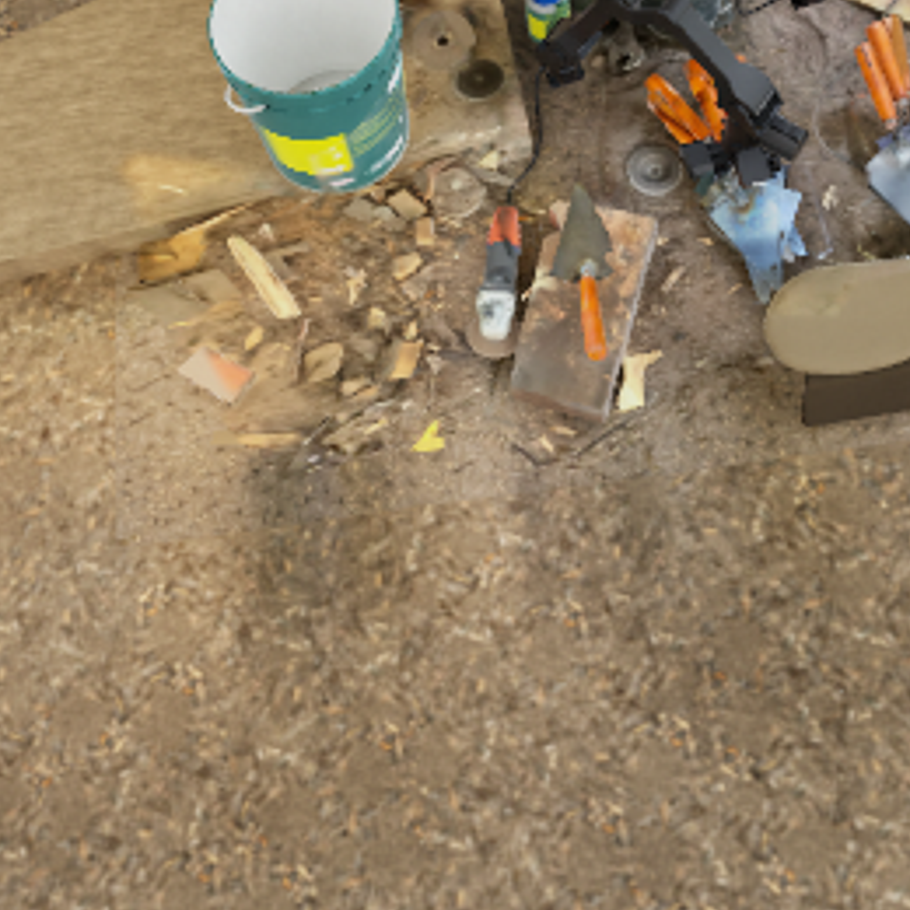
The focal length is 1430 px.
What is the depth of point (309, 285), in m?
2.54
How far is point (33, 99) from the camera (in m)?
2.66
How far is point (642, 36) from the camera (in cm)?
269.8
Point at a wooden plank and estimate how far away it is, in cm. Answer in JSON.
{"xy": [131, 82], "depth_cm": 265.6}
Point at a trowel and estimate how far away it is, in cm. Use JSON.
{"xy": [764, 211], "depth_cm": 245.7}
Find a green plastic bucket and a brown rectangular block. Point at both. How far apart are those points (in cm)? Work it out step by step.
Green plastic bucket: pixel (320, 19), depth ≈ 247.7 cm
Brown rectangular block: pixel (558, 351), depth ≈ 236.3 cm
Gap across the image ≈ 69.6 cm
Depth gap = 247.7 − 236.3 = 11.4 cm
Distance = √(gap across the image² + depth gap²) = √(69.6² + 11.4²) = 70.5 cm
